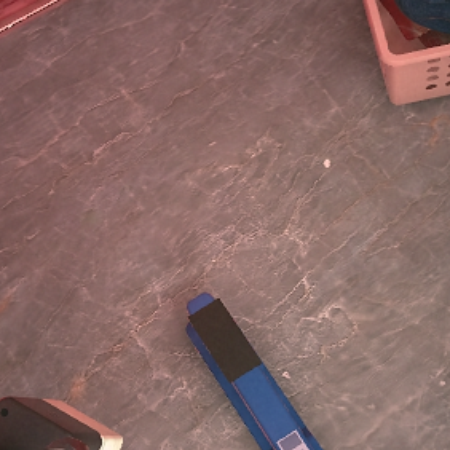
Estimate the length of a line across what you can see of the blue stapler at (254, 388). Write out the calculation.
Real size ≈ 3.7 cm
Edge pixels: (231, 404), (272, 377)
Size in pixels = √((272 - 231)² + (404 - 377)²) = 49 px
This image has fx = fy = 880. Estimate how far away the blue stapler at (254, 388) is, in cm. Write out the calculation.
Depth = focal length · real size / size in pixels = 880 · 3.7 / 49 = 66.4 cm
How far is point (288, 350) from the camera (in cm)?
67.5
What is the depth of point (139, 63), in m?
0.793
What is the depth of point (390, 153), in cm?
71.8
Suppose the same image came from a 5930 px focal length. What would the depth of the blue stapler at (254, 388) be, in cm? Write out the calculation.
Depth = focal length · real size / size in pixels = 5930 · 3.7 / 49 = 447.8 cm
